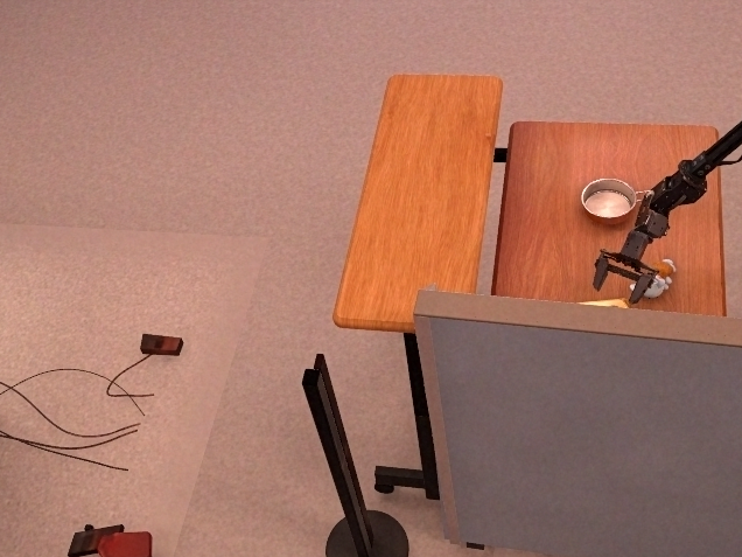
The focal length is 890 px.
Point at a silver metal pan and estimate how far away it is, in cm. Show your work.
Position in the image: (606, 206)
Endpoints: (582, 191), (632, 209)
Size in pixels = √((632 - 582)² + (209 - 191)²) = 53 px
Actual size ≈ 9.8 cm
Depth = focal length · actual size / size in pixels = 890 · 9.8 / 53 = 164.6 cm
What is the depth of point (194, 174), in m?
2.766
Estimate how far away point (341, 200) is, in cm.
263.2
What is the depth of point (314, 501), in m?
2.101
